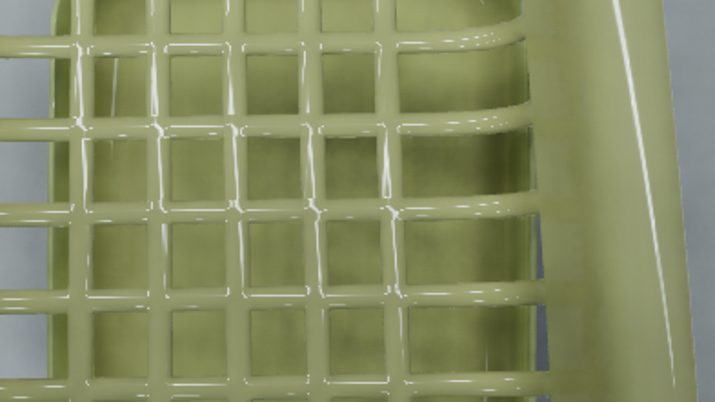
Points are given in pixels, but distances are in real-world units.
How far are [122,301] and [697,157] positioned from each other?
0.116 metres

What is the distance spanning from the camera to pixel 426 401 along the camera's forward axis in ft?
0.589

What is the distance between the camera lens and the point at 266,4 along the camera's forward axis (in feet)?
0.602

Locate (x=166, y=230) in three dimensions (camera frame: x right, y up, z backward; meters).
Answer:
(-0.021, -0.003, -0.106)

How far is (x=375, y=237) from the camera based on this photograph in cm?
18.1

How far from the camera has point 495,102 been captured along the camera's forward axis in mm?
179

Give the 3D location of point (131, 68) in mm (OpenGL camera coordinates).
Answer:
(-44, 26, -185)

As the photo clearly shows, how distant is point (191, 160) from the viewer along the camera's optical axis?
18.4cm

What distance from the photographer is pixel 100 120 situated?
0.352 ft

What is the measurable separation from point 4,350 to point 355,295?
109 millimetres

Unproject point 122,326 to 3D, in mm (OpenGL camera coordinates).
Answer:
(-46, -24, -183)

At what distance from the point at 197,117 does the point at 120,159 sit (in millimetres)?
81

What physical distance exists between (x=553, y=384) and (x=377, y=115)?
3.5 cm

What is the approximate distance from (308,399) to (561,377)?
27 millimetres

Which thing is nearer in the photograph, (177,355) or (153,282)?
(153,282)

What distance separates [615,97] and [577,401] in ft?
0.100

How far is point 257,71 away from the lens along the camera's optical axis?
183 mm

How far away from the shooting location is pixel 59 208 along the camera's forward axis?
0.105 meters

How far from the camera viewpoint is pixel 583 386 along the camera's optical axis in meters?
0.099
